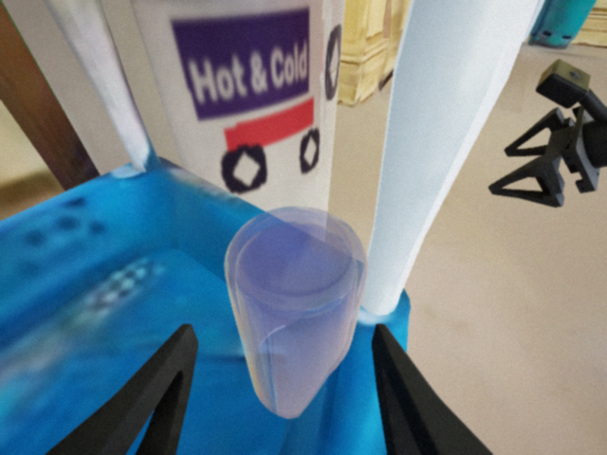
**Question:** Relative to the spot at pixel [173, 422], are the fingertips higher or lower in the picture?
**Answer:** higher

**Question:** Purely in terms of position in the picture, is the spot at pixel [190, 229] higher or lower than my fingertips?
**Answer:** higher

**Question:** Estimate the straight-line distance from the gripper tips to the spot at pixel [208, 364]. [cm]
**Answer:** 14.0 cm

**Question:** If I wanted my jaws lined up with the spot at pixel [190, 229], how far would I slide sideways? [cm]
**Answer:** left by 10.3 cm

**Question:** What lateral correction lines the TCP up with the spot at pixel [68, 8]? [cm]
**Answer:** left by 14.4 cm

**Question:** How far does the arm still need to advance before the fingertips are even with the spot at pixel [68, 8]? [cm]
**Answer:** 16.9 cm

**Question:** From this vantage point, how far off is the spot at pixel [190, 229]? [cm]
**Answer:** 27.9 cm

